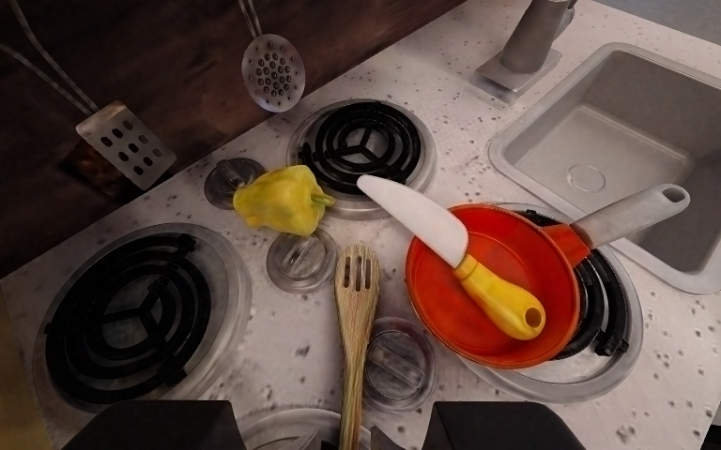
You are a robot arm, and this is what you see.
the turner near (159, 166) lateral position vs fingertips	left: 11.7 centimetres
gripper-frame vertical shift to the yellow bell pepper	up: 11.5 centimetres
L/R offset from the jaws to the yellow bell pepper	left: 4.3 centimetres
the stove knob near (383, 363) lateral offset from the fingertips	right: 2.0 centimetres
